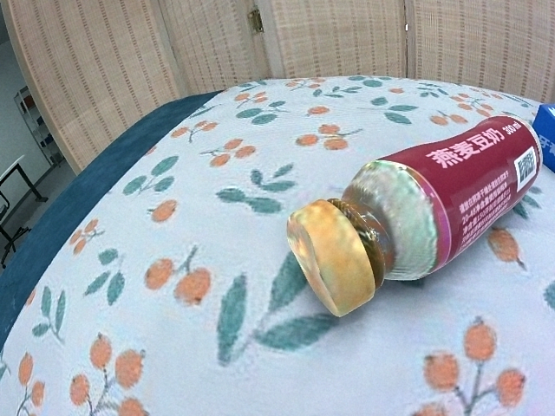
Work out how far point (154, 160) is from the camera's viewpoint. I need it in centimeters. approx. 25.6 centimeters
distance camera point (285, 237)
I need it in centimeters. approx. 13.7 centimeters
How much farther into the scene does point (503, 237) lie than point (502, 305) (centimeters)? approx. 2.5 centimeters
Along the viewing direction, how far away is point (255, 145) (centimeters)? approx. 22.3 centimeters
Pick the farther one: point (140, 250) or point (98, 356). point (140, 250)
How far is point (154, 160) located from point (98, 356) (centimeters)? approx. 22.0 centimeters
